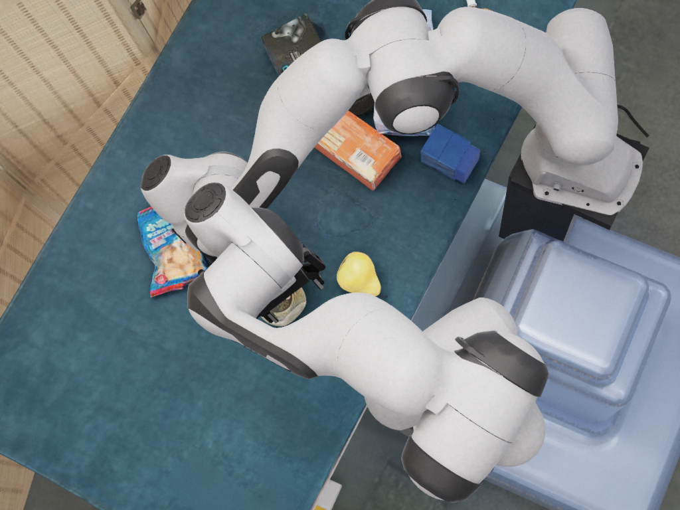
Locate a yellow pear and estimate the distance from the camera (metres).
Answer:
(356, 267), 1.996 metres

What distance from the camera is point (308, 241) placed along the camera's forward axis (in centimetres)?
209.1

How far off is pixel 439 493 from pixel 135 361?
3.025 ft

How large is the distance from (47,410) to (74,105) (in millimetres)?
673

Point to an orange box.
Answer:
(379,157)

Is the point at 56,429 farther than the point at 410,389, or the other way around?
the point at 56,429

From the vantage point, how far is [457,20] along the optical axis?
1.550 meters

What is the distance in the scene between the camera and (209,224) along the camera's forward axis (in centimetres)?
151.3

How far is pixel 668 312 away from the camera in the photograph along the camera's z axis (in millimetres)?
2431

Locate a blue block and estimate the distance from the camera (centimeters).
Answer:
(439,135), 205.2 centimeters

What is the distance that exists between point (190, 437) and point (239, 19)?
842mm

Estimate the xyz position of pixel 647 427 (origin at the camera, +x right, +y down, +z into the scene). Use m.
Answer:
(0.667, 0.375, 2.373)

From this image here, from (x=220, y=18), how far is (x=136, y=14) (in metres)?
0.191

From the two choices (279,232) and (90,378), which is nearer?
(279,232)

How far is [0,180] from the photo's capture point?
7.936 feet

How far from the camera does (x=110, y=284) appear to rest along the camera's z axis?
210.7cm

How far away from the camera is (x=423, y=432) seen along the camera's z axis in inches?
51.53

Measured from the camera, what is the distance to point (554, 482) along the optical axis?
2.363m

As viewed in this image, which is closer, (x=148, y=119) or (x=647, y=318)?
(x=647, y=318)

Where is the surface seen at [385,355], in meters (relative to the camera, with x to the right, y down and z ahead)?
(0.053, 0.118, 1.281)
